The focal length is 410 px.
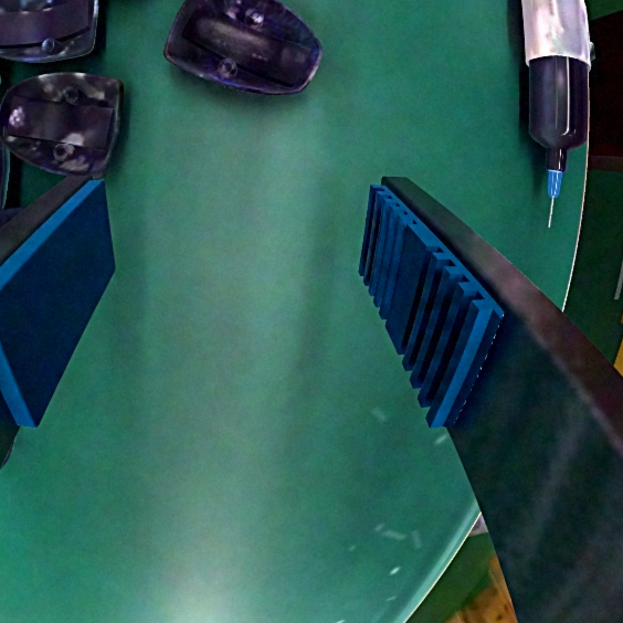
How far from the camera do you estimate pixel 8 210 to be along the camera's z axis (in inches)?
4.18

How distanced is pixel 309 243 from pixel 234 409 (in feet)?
0.24

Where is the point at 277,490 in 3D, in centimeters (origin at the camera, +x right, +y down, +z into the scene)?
(-1.2, 8.6, 18.3)

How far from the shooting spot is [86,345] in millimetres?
143

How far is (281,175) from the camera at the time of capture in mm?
134

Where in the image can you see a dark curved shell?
[270, 51]

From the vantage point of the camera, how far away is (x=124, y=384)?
0.15m

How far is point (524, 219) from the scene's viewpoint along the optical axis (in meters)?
0.16

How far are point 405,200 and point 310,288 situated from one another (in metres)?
0.08

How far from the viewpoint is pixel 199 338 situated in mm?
149

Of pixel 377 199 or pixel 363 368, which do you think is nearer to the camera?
pixel 377 199

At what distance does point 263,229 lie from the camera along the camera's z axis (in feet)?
0.46

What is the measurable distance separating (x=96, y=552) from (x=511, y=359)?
0.24 m

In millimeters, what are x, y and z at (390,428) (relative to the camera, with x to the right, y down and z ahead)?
(37, 53, 181)

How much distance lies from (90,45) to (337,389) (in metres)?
0.16

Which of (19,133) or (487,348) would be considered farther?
(19,133)

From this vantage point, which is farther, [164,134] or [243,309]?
[243,309]

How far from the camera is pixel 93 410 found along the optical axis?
15.3cm
